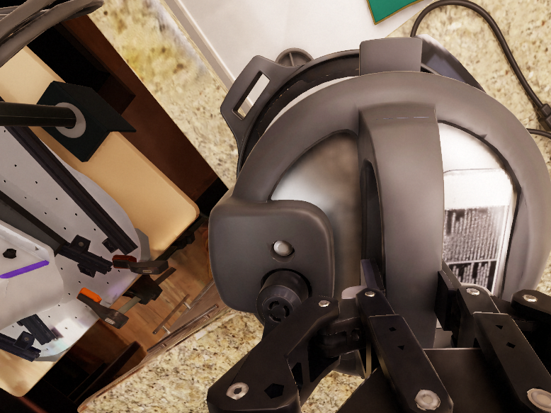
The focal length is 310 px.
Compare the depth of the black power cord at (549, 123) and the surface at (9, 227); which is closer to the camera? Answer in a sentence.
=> Checking the black power cord at (549, 123) against the surface at (9, 227), the one with less depth is the black power cord at (549, 123).
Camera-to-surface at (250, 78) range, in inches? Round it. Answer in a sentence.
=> The distance between the camera and the surface at (250, 78) comes out to 11 inches.
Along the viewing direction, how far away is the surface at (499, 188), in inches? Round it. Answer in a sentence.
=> Seen from the camera, the surface at (499, 188) lies at a depth of 7 inches.
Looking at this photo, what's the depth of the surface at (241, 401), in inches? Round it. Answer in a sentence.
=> Measured from the camera, the surface at (241, 401) is 3 inches away.
